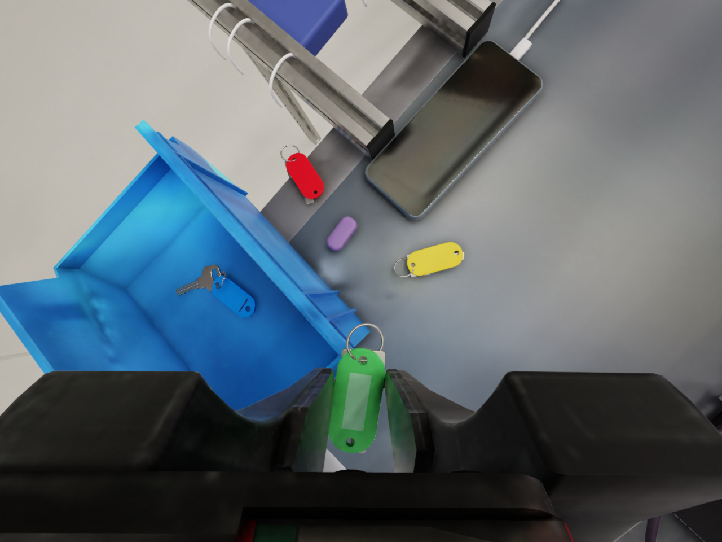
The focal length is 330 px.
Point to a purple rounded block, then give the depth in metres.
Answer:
(335, 241), 0.298 metres

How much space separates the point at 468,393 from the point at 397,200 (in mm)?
175

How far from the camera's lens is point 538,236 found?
0.280 m

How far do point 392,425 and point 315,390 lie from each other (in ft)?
0.119

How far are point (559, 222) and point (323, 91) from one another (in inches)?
9.10

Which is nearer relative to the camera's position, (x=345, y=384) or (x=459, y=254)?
(x=345, y=384)

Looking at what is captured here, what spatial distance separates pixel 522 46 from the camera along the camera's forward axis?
0.927ft

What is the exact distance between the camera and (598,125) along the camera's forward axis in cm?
27.6

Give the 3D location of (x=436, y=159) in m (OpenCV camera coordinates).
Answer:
(0.065, -0.096, 0.286)

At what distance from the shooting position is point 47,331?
238 millimetres

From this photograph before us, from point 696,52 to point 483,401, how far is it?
329 millimetres

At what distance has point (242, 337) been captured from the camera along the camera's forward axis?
1.029 ft

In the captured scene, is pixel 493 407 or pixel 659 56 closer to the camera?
pixel 493 407

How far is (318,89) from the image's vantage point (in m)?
0.285

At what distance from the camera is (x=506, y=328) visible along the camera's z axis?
28.0cm

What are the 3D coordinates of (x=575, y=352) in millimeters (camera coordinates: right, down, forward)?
(174, 66, 271)

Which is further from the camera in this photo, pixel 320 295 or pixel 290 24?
pixel 290 24

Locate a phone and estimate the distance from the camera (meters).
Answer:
(417, 158), 0.289 meters

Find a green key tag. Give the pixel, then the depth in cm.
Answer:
(361, 419), 15.1 cm

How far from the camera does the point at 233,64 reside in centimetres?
31.2
